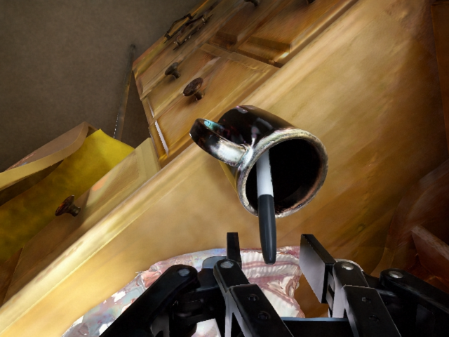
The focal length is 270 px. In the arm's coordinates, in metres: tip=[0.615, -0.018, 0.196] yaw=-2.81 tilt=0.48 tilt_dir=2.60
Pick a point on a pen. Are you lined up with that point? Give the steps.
Pen: at (266, 174)
Where the gripper would land: (210, 155)
Gap right in the picture ≈ 0.025 m
Gap up in the picture ≈ 0.016 m (measured in the arm's xy plane; from this camera angle, the point appears below the landing spot)
Picture right, in the arm's axes = (cos(yaw), sin(yaw)) = (cos(-2.81), sin(-2.81)) = (-0.946, -0.326)
Picture up, in the arm's axes = (-sin(yaw), cos(yaw)) = (0.326, -0.946)
Move = gap right * picture right + gap up * picture up = 0.025 * (-0.946, -0.326) + 0.016 * (0.326, -0.946) = (-0.018, -0.023) m
Goal = tip + move = (0.615, -0.018) + (-0.018, -0.023) = (0.597, -0.041) m
Length of the move = sqrt((-0.018)^2 + (-0.023)^2) = 0.029 m
Lined up (within 0.02 m)? 0.029 >= 0.02, so no
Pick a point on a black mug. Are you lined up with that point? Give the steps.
Black mug: at (290, 166)
Where the gripper would land: (210, 155)
Gap right in the picture ≈ 0.060 m
Gap up in the picture ≈ 0.006 m (measured in the arm's xy plane; from this camera angle, the point appears below the landing spot)
Picture right, in the arm's axes = (cos(yaw), sin(yaw)) = (cos(-2.81), sin(-2.81)) = (-0.946, -0.326)
Picture up, in the arm's axes = (-sin(yaw), cos(yaw)) = (0.326, -0.946)
Move = gap right * picture right + gap up * picture up = 0.060 * (-0.946, -0.326) + 0.006 * (0.326, -0.946) = (-0.055, -0.025) m
Goal = tip + move = (0.615, -0.018) + (-0.055, -0.025) = (0.560, -0.043) m
Length of the move = sqrt((-0.055)^2 + (-0.025)^2) = 0.060 m
Lined up (within 0.02 m)? 0.060 >= 0.02, so no
